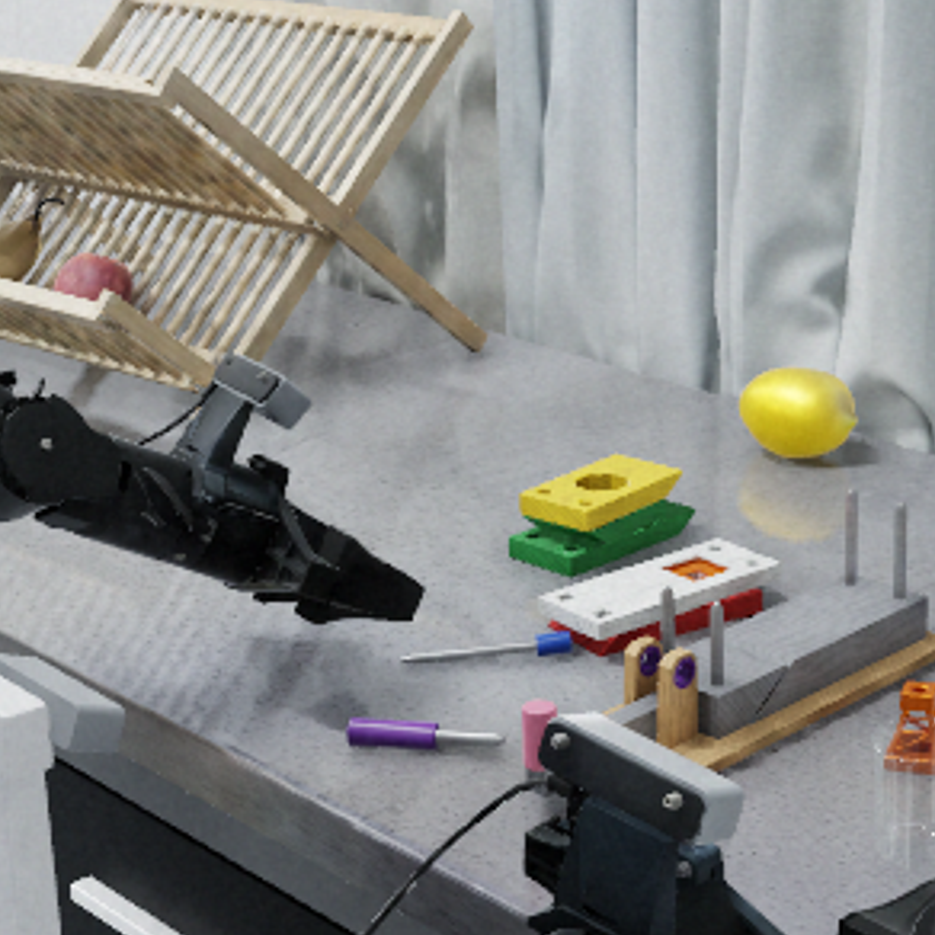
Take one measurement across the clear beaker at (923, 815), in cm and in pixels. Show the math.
Real size ≈ 7.3 cm
Opposite edges: (923, 718), (923, 870)
Apparent size = 870 - 718 = 152 px
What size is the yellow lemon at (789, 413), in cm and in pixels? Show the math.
Real size ≈ 8.0 cm
Opposite edges: (740, 413), (854, 413)
Apparent size = 854 - 740 = 114 px
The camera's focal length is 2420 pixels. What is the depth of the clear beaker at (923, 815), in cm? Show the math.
Depth = focal length * real size / apparent size = 2420 * 7.3 / 152 = 116.2 cm
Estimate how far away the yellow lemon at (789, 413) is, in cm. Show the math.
Depth = focal length * real size / apparent size = 2420 * 8.0 / 114 = 169.8 cm
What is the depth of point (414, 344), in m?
2.011
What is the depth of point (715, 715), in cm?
125.3
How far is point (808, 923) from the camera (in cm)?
109.7
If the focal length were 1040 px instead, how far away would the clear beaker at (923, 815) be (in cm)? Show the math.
Depth = focal length * real size / apparent size = 1040 * 7.3 / 152 = 49.9 cm
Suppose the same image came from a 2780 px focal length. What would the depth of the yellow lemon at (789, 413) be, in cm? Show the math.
Depth = focal length * real size / apparent size = 2780 * 8.0 / 114 = 195.1 cm
